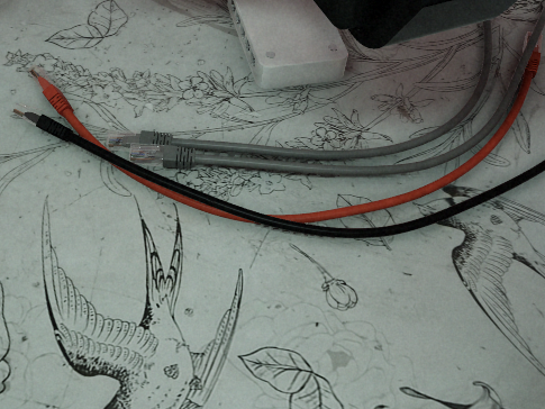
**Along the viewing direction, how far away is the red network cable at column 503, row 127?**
I'd say 559 mm.

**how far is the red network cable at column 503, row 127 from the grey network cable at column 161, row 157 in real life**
roughly 242 mm

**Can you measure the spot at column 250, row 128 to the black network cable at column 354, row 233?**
Close to 110 mm.

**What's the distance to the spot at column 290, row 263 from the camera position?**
The depth is 477 mm.

